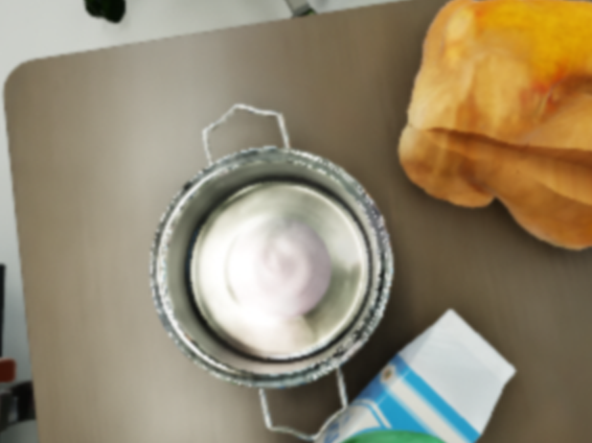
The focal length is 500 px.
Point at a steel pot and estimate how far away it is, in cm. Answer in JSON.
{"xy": [310, 285], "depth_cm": 23.4}
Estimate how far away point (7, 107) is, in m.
0.24
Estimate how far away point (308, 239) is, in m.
0.24
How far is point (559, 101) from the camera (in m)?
0.21
